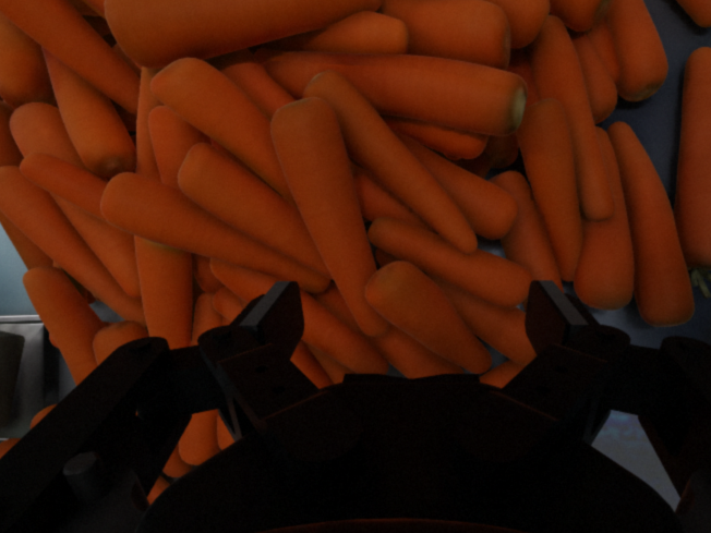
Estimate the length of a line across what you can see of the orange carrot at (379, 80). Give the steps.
Real span ≈ 19.3 cm
Endpoints: (267, 60), (524, 106)
Span in the image = sqrt((524 - 267)^2 + (106 - 60)^2) = 261 px
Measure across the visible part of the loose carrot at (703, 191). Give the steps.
Real span ≈ 21.8 cm
Endpoints: (703, 46), (703, 297)
Span in the image = 297 - 46 = 251 px
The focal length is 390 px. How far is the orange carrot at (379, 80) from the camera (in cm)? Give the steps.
Distance = focal length * real span / span in the image = 390 * 19.3 / 261 = 28.8 cm
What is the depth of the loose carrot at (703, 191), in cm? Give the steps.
Distance = focal length * real span / span in the image = 390 * 21.8 / 251 = 33.9 cm
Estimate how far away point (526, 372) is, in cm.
7.9
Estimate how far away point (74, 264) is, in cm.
36.0
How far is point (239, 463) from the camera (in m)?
0.067
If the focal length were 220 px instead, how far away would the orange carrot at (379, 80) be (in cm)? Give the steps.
Distance = focal length * real span / span in the image = 220 * 19.3 / 261 = 16.3 cm
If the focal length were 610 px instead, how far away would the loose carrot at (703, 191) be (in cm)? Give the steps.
Distance = focal length * real span / span in the image = 610 * 21.8 / 251 = 53.0 cm
